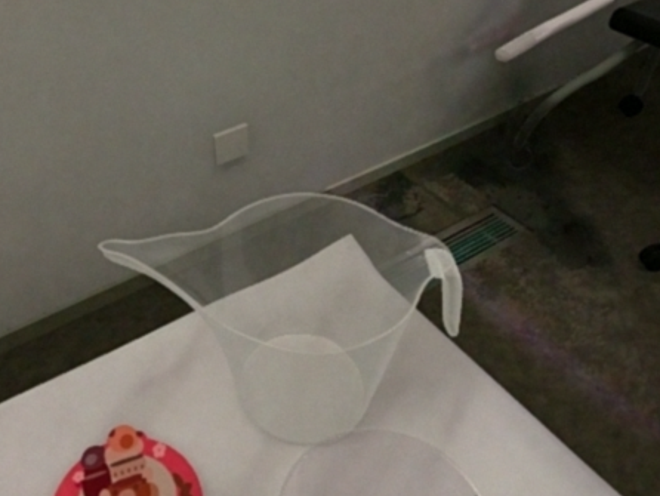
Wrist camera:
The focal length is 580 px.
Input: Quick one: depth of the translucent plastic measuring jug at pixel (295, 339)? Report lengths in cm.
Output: 52.2
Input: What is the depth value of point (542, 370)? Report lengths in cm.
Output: 141.1
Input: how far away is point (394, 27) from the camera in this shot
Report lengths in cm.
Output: 156.1
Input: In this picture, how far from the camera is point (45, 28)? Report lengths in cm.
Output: 98.2
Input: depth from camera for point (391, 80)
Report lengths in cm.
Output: 167.5
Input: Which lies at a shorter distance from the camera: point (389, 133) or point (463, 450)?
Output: point (463, 450)
